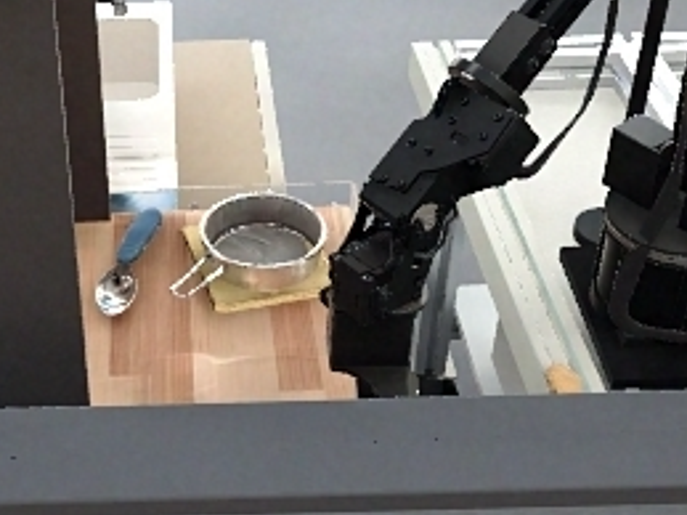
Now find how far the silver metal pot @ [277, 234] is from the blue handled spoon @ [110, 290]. 145 mm
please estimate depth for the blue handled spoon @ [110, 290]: 941 mm
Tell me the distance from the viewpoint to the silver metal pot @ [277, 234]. 1001 mm
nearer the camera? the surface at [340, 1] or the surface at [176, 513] The surface at [176, 513]
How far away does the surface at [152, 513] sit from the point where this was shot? 558 mm
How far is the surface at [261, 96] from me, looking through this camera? 1341 mm
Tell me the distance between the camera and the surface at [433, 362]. 1538 mm
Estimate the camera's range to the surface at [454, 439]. 595 mm
